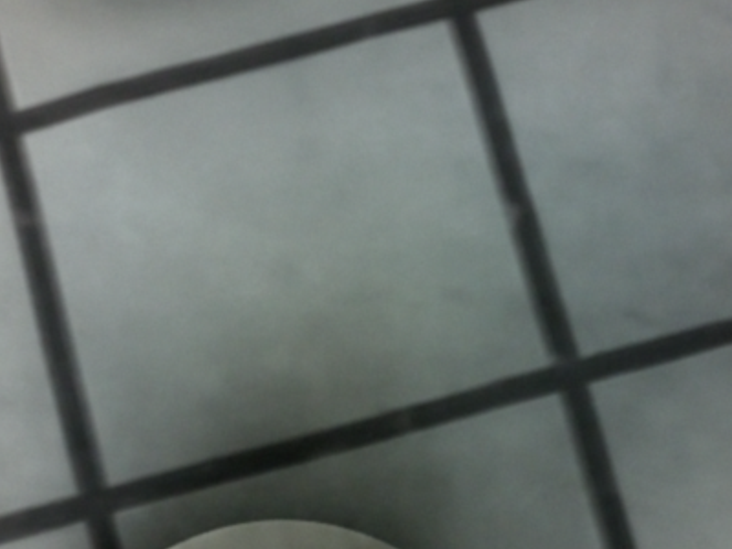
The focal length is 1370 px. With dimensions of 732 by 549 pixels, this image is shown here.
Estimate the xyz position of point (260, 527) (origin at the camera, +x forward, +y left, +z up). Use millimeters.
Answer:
(108, 8, -20)

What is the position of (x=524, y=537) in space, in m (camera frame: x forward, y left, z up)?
(0.133, -0.015, -0.026)

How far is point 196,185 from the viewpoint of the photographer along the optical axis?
0.138 m

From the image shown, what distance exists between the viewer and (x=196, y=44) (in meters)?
0.141

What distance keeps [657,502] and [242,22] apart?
64 millimetres

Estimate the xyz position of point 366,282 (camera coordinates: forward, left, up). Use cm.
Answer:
(13.7, 0.0, -0.1)

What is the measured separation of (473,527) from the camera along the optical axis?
13.3 centimetres

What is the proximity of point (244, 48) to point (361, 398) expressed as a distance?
0.124ft

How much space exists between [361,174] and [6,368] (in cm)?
4.0

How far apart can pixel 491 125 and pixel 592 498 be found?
0.126ft

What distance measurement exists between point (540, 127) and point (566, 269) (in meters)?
0.015

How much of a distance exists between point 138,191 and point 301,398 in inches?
1.04

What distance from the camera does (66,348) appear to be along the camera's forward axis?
13.4 centimetres

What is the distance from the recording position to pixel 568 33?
0.141 meters

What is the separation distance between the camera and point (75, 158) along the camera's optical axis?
0.454ft

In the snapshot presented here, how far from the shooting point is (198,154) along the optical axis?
0.138 m

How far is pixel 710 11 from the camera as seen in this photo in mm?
141

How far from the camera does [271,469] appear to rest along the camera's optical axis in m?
0.133
